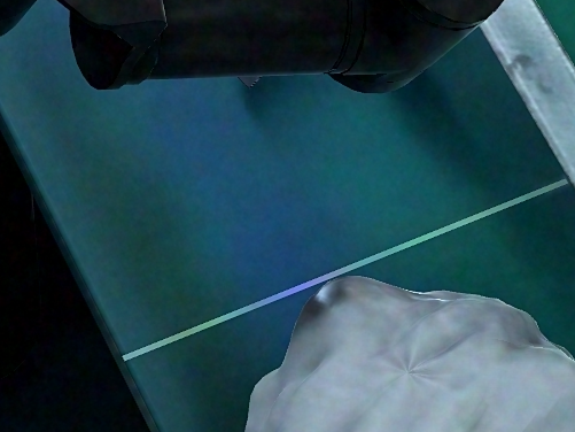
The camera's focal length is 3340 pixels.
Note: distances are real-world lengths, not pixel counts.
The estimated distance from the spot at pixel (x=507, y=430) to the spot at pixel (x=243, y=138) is 1.1 feet.
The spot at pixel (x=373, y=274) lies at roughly 7.3 feet from the camera.
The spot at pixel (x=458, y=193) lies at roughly 7.4 feet from the camera.
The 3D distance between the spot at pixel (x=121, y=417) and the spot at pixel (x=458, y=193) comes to 2.6 feet.
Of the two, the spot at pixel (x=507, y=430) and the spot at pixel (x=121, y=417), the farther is the spot at pixel (x=121, y=417).
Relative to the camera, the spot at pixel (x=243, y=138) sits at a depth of 7.4 feet.
